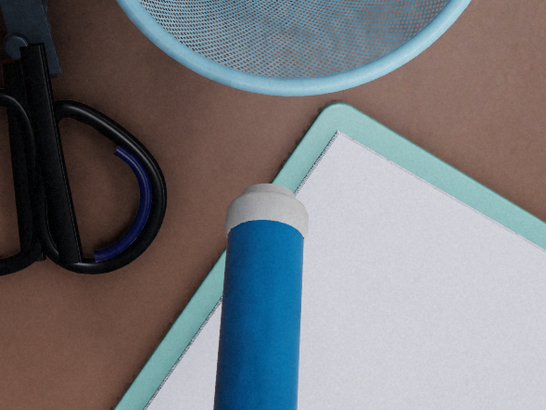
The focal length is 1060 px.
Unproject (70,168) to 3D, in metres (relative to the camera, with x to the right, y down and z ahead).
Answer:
(-0.069, -0.012, 0.364)

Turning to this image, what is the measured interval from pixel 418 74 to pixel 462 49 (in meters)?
0.017

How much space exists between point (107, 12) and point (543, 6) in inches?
5.66

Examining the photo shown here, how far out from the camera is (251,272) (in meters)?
0.184

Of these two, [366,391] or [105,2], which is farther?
[366,391]

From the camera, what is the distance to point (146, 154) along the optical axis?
35.8 cm

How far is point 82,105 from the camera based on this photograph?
0.349 metres

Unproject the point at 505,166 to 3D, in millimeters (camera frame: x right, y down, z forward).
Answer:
(84, -14, 378)

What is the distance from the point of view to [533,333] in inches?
15.92

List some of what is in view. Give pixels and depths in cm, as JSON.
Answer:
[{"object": "black scissors", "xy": [43, 160], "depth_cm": 35.4}, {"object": "blue marker", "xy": [261, 346], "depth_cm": 17.7}]

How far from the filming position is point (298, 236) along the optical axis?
7.54 inches

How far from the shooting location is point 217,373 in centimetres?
17.9

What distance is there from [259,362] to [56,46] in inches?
7.78

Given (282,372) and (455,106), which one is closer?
(282,372)

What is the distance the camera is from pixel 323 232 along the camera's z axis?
376 mm

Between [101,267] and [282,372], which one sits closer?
[282,372]

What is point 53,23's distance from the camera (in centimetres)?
34.1

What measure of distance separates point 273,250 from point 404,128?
7.49 inches
